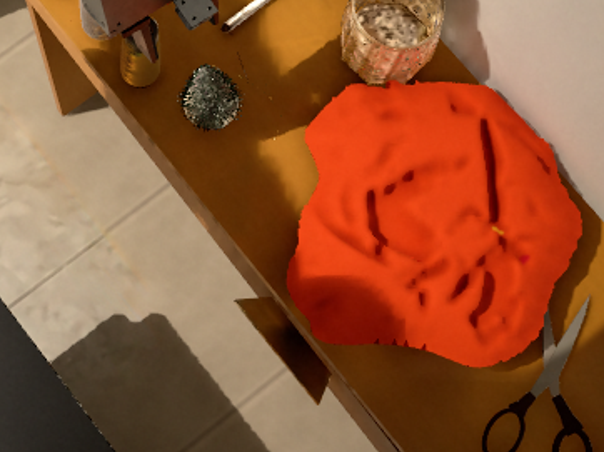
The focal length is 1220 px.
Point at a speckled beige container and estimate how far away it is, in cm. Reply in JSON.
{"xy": [379, 37], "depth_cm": 125.2}
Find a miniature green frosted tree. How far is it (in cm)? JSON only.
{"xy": [216, 94], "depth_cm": 112.7}
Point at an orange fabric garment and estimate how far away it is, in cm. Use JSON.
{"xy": [461, 217], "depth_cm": 115.1}
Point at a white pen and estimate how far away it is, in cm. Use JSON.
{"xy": [241, 15], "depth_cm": 124.9}
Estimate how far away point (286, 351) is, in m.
1.222
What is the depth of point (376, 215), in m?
1.162
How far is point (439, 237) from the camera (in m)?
1.145
